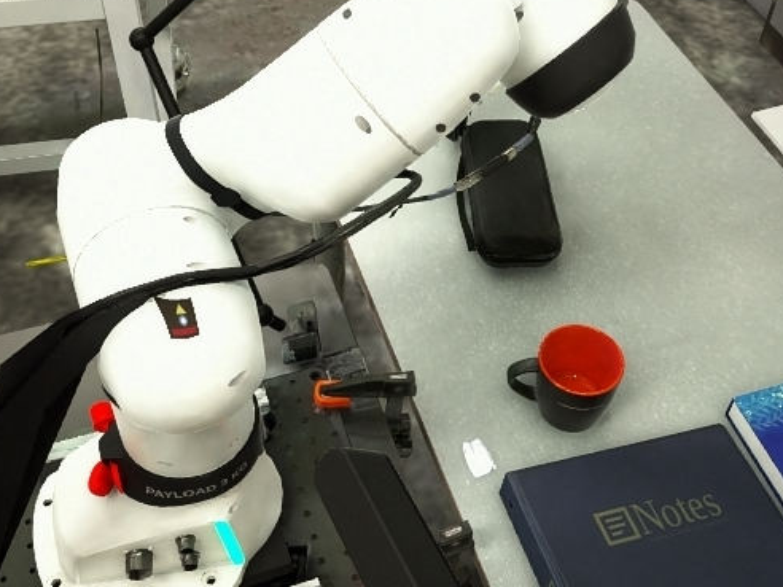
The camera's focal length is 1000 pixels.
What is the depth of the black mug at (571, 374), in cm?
106.8
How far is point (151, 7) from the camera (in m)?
2.401
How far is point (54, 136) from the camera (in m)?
2.481
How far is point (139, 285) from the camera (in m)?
0.603
